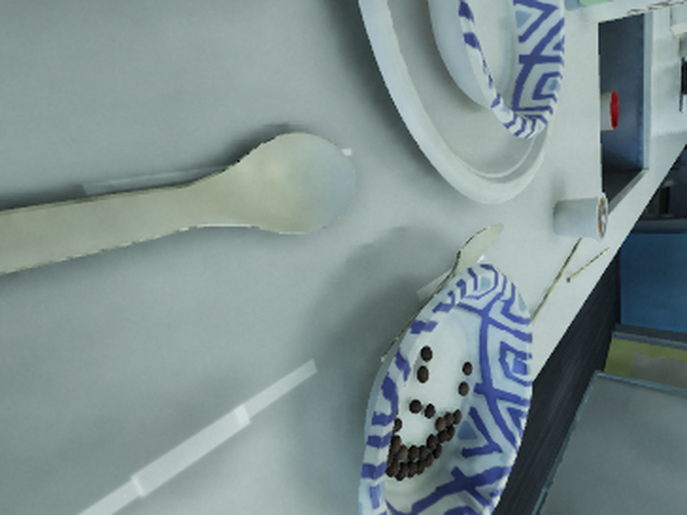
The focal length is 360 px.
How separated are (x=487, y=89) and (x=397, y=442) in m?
0.185

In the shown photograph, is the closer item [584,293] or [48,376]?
[48,376]

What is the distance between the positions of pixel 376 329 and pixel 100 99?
0.130 metres

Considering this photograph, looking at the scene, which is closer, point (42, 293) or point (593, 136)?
point (42, 293)

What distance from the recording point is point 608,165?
2.801 ft

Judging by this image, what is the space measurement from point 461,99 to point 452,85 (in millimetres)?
12

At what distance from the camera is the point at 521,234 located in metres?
0.281

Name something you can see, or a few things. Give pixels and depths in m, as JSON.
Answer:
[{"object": "coffee pod", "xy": [578, 212], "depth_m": 0.302}, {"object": "patterned bowl", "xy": [497, 310], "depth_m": 0.201}]

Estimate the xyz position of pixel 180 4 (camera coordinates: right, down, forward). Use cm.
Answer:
(-4.4, -7.6, 12.2)

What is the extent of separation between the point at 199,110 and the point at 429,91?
121 mm

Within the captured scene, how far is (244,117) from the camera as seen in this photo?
0.444ft

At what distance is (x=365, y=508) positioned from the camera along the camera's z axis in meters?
0.133

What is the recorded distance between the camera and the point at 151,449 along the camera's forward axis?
4.94 inches

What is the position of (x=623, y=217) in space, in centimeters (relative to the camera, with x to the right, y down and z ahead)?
(54.7, -7.9, 56.9)

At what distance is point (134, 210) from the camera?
0.365ft

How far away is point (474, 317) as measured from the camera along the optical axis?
0.210 meters

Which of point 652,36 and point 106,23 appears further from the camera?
point 652,36

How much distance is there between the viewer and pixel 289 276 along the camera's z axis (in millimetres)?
149
